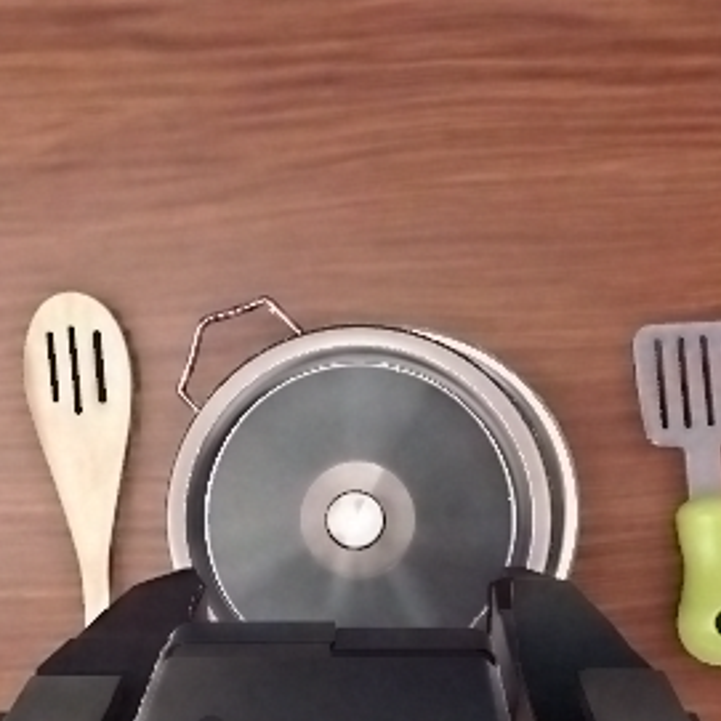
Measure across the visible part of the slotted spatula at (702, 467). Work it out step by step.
Real size ≈ 9.9 cm
Endpoints: (691, 322), (719, 664)
Apparent size = √((719 − 691)² + (664 − 322)²) = 343 px
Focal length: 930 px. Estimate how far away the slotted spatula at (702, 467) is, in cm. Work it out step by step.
Distance from the camera = focal length × real size ÷ apparent size = 930 × 9.9 ÷ 343 = 26.8 cm
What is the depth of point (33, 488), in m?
0.280
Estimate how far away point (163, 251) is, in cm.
27.9
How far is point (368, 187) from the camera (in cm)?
27.8
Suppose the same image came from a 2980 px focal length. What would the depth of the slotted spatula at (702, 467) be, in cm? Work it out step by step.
Distance from the camera = focal length × real size ÷ apparent size = 2980 × 9.9 ÷ 343 = 86.0 cm
